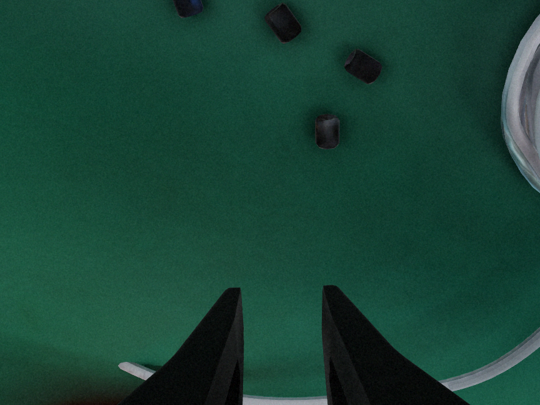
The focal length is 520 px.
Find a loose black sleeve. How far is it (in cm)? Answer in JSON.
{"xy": [329, 133], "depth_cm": 15.5}
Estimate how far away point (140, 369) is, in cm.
19.9
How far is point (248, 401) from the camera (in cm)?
19.1
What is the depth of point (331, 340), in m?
0.095
